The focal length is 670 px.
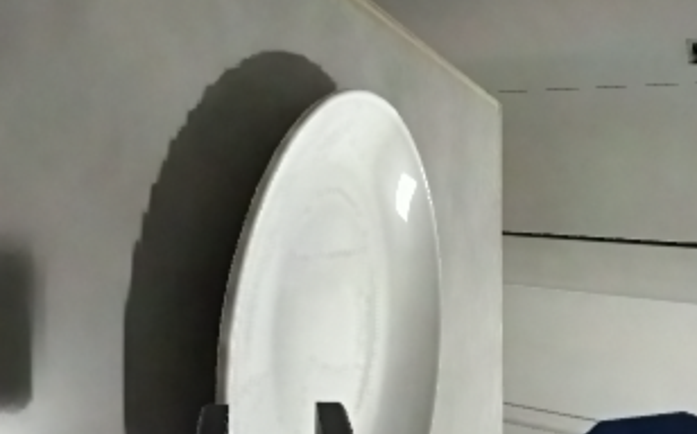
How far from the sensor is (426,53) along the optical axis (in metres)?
0.43

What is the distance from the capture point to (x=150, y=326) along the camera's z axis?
0.20 m

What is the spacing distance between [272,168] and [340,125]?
0.07m

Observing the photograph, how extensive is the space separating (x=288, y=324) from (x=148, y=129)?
0.316 ft

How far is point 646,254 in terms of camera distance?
1.72 metres

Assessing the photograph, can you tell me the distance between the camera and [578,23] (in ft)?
5.83

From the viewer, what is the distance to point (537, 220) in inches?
71.84

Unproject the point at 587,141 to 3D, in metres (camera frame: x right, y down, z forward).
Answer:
(0.583, -0.206, 1.774)

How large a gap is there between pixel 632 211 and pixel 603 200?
0.07 metres

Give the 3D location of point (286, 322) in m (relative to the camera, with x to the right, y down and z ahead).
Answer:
(-0.025, 0.037, 0.254)

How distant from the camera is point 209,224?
8.89 inches

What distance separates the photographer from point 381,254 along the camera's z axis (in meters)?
0.34

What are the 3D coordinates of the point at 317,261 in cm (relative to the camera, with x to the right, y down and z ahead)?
(-1.4, 1.6, 27.5)

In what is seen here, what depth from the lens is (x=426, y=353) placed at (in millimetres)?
366

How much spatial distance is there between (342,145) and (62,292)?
0.15 metres

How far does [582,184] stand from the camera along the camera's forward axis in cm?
178.1
